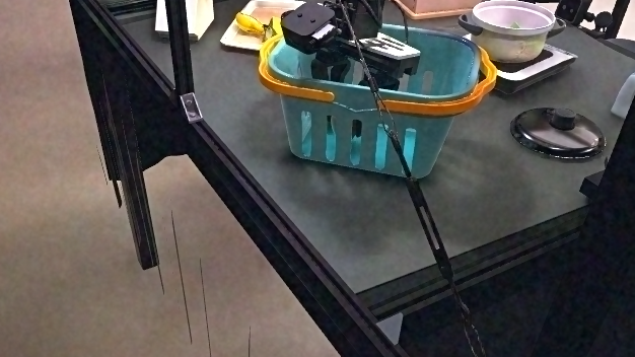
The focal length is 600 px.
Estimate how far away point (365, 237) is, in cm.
65.1
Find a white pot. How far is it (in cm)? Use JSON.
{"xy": [498, 22], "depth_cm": 94.7}
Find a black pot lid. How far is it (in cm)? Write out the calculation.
Pixel: (551, 124)
Edge pixels: (511, 133), (603, 133)
Apparent size = 603 - 511 = 92 px
Actual size ≈ 11.5 cm
Distance = focal length × actual size / apparent size = 600 × 11.5 / 92 = 75.0 cm
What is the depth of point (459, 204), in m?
0.694
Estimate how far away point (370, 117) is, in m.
0.673
